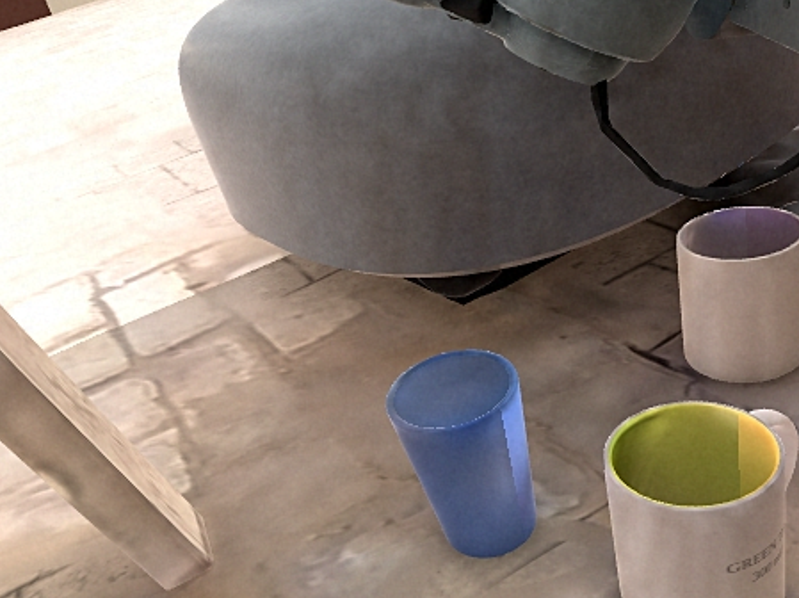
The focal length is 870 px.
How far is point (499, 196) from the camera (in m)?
0.632
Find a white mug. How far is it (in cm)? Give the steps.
Location: (730, 276)
Edges: (742, 206), (742, 382)
Size in the image = 382 − 206 = 176 px
Physical size ≈ 12.4 cm
Depth = focal length × physical size / size in the image = 870 × 12.4 / 176 = 61.3 cm
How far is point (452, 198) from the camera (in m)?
0.635
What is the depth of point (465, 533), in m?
0.509
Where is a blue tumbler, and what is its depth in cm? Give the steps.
Location: (492, 481)
Edges: (446, 352), (475, 556)
Size in the image = √((475 − 446)² + (556 − 352)²) = 206 px
Physical size ≈ 12.3 cm
Depth = focal length × physical size / size in the image = 870 × 12.3 / 206 = 51.9 cm
